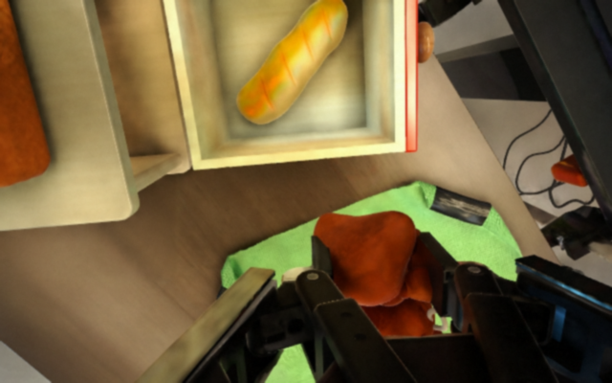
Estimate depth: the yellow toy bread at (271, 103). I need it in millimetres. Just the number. 237
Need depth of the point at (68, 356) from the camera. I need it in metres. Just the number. 0.324
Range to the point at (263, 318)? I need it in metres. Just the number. 0.110
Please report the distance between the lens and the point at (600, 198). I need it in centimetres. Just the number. 29.6
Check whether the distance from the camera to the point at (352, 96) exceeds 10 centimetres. Yes
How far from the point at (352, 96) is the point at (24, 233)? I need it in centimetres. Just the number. 29.0
